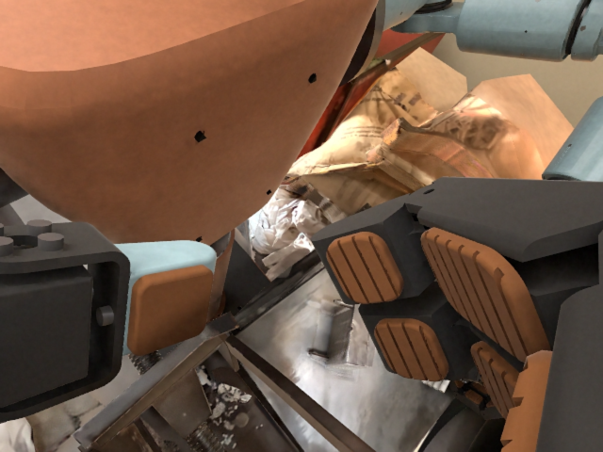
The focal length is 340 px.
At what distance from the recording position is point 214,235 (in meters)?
0.400

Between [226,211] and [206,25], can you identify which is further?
[226,211]

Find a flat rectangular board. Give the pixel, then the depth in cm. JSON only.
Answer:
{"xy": [252, 315], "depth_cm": 57.3}

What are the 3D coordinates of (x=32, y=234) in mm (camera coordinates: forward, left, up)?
(63, 49, -2)

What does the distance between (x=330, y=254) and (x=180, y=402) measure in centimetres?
43.5

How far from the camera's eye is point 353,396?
55.3cm

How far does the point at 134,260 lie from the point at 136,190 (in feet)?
0.522

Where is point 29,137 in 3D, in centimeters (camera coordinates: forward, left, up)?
(14.8, 11.7, 3.8)

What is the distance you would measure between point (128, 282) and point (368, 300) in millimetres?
53

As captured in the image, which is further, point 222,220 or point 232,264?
point 232,264

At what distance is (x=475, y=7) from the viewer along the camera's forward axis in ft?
1.385

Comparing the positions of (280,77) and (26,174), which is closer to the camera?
(26,174)

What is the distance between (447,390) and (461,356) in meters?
0.612

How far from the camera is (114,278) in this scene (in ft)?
0.225

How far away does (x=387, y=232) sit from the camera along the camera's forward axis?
0.243 ft

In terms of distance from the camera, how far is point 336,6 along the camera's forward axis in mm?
217

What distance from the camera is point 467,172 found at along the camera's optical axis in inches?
29.02

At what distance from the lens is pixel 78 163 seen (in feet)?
0.562
